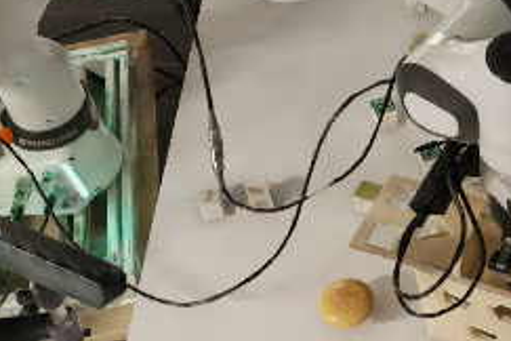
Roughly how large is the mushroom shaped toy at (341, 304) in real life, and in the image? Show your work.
Actual span ≈ 7.1 cm
Endpoints: (319, 312), (373, 294)
Span in pixels = √((373 − 319)² + (312 − 294)²) = 57 px
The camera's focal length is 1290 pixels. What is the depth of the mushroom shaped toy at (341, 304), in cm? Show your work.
Distance from the camera = focal length × actual span ÷ span in pixels = 1290 × 7.1 ÷ 57 = 160.7 cm
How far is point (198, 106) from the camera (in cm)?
192.2
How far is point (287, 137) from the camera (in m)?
1.85
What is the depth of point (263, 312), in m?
1.67
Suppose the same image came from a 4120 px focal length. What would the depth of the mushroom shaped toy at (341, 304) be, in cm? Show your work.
Distance from the camera = focal length × actual span ÷ span in pixels = 4120 × 7.1 ÷ 57 = 513.2 cm
